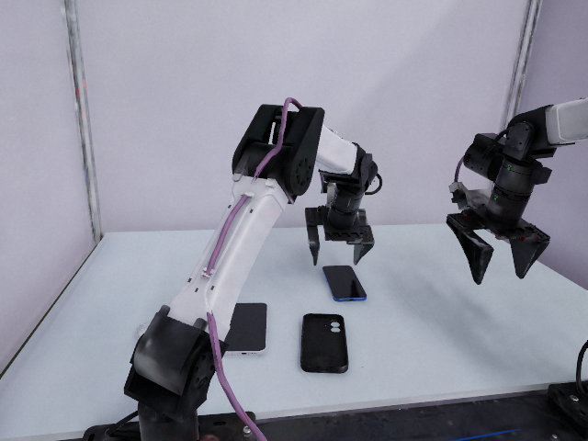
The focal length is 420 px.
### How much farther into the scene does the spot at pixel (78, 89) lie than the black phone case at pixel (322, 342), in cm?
My estimate is 30.0 centimeters.

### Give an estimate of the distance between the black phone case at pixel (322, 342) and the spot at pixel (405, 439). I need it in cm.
roughly 21.6 centimeters

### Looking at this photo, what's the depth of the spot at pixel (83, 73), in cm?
Its depth is about 101.4 centimeters.

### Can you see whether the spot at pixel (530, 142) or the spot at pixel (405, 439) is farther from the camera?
The spot at pixel (530, 142), by depth.

